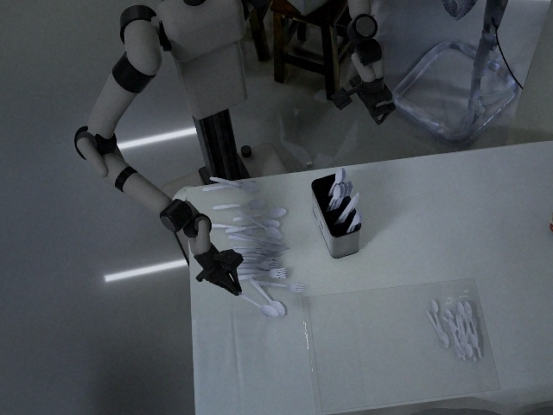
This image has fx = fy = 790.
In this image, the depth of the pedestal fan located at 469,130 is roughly 3.1 metres.
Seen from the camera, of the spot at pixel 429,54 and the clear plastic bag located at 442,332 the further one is the spot at pixel 429,54.
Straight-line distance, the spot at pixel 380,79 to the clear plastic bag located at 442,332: 0.7 metres.
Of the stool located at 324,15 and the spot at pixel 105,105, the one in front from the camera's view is the spot at pixel 105,105.
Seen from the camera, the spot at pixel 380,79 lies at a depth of 2.0 metres.
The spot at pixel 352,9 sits 1.9 metres from the camera.
